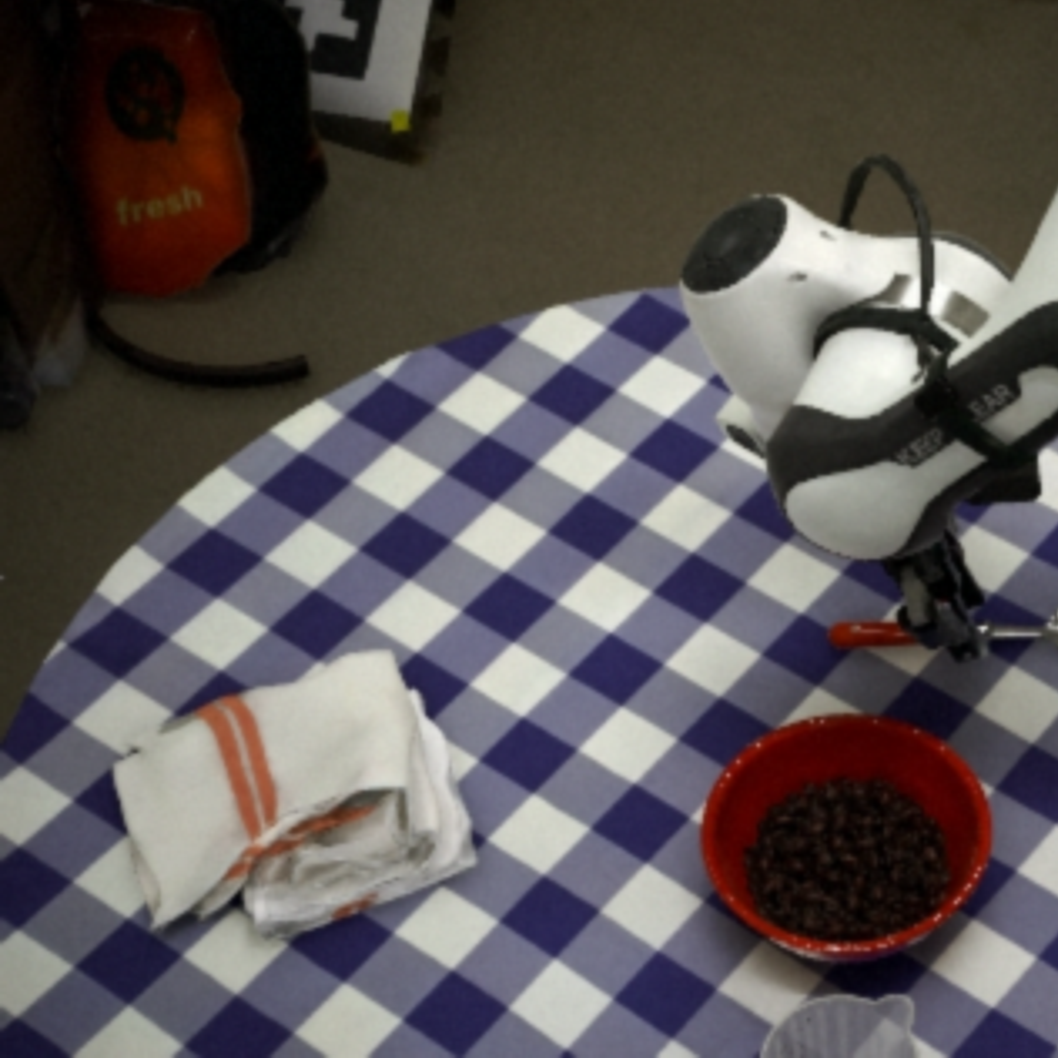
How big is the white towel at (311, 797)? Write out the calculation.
True size ≈ 19.4 cm
Edge pixels: (130, 860), (448, 751)
Size in the image = √((448 - 130)² + (860 - 751)²) = 336 px
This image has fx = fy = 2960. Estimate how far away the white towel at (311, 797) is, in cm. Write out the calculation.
Distance = focal length · true size / size in the image = 2960 · 19.4 / 336 = 170.9 cm
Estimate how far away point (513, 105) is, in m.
3.275
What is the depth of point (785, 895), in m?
1.676
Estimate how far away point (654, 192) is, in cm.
317.6
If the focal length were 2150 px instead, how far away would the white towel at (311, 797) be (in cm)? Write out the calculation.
Distance = focal length · true size / size in the image = 2150 · 19.4 / 336 = 124.1 cm
